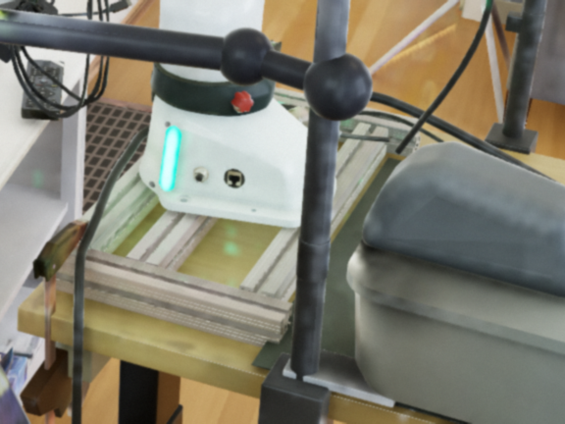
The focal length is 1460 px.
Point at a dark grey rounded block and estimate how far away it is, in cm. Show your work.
Location: (446, 201)
Opposite edges: (470, 273), (501, 159)
Size in the image = √((501 − 470)² + (273 − 159)²) = 118 px
Actual size ≈ 10.8 cm
Distance = focal length × actual size ÷ size in the image = 1460 × 10.8 ÷ 118 = 133.6 cm
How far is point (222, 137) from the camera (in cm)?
157.1
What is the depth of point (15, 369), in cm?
228.4
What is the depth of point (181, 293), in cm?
146.4
